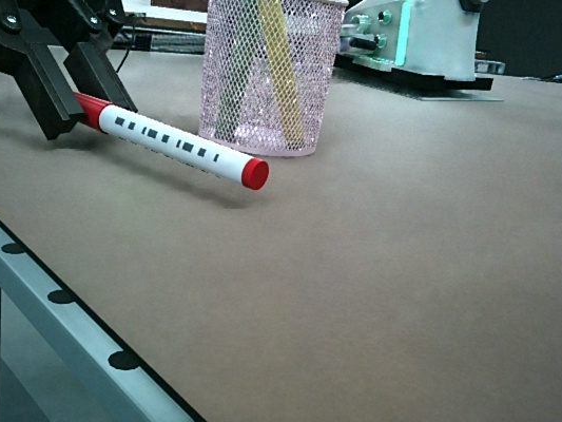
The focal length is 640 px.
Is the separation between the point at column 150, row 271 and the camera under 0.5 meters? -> yep
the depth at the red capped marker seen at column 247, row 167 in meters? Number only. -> 0.287
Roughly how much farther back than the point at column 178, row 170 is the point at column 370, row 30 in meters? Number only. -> 0.510
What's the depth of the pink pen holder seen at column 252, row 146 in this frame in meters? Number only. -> 0.405
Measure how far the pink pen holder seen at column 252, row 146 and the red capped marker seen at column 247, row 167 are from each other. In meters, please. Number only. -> 0.120
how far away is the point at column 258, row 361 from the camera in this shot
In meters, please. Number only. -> 0.176
